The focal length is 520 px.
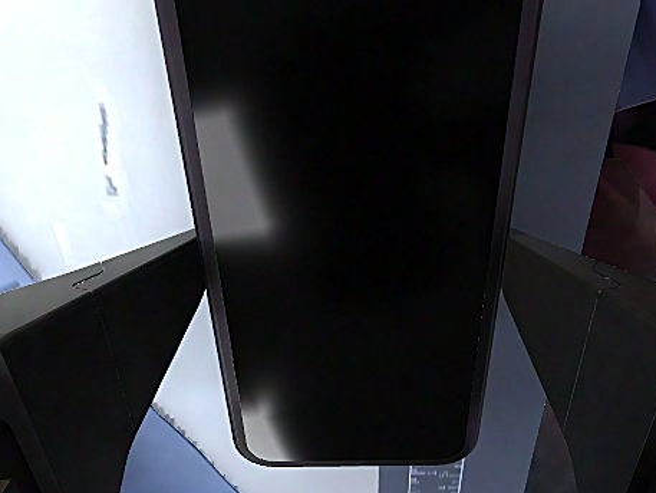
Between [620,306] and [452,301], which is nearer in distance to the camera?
[620,306]

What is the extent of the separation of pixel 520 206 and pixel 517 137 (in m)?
0.06

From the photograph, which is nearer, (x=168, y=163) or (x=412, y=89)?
(x=412, y=89)

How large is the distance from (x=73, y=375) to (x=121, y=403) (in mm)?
18

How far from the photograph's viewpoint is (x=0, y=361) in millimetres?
80

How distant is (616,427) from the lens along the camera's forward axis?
0.09 meters

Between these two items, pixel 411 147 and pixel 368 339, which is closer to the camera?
pixel 411 147

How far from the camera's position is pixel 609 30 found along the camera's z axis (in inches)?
5.28

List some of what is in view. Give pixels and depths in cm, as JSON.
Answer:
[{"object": "mobile phone", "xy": [326, 299], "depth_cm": 14.4}]

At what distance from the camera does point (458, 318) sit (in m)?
0.15

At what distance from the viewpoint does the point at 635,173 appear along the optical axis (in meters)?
0.57

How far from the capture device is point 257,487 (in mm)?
259

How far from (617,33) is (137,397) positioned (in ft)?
0.50

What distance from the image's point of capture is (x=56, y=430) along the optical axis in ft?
0.30

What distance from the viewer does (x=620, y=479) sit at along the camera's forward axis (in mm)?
91

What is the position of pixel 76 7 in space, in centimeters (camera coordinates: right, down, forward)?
(-6.7, -6.5, 13.9)

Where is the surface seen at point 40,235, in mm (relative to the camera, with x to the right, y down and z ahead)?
(-94, -5, 183)

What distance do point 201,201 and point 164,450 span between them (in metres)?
0.15
